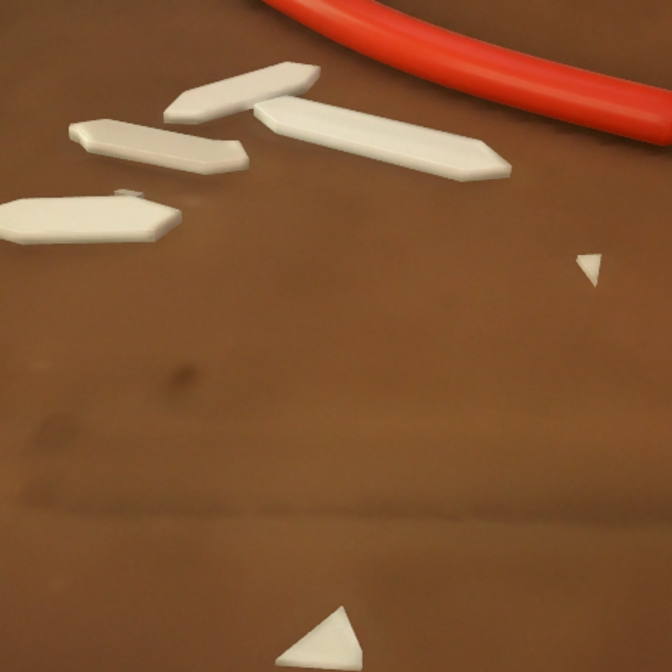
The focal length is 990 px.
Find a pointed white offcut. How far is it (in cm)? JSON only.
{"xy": [419, 151], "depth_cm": 19.7}
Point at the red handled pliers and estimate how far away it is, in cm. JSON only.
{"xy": [573, 86], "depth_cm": 20.2}
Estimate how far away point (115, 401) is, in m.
0.151
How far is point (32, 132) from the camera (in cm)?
21.2
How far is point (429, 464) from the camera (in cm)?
14.1
